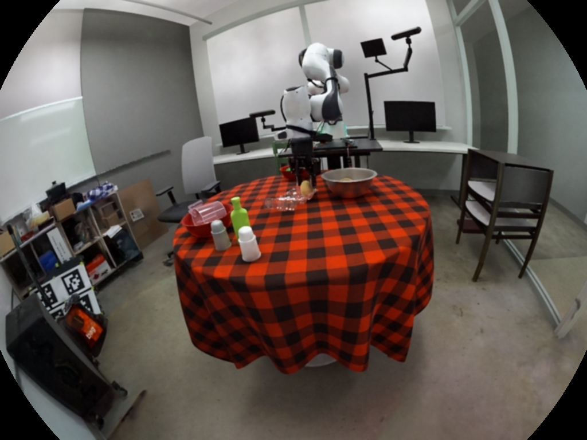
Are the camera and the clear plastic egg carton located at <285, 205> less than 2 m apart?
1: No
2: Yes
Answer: 2: Yes
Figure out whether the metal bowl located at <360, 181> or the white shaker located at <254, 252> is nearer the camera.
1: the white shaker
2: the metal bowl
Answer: 1: the white shaker
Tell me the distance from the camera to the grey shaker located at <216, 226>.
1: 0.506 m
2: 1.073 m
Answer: 1: 0.506 m
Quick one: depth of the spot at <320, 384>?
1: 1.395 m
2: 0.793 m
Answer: 2: 0.793 m
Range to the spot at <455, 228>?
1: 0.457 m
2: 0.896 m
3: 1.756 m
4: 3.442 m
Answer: 3: 1.756 m
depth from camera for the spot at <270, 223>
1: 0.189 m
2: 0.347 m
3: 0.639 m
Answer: 3: 0.639 m
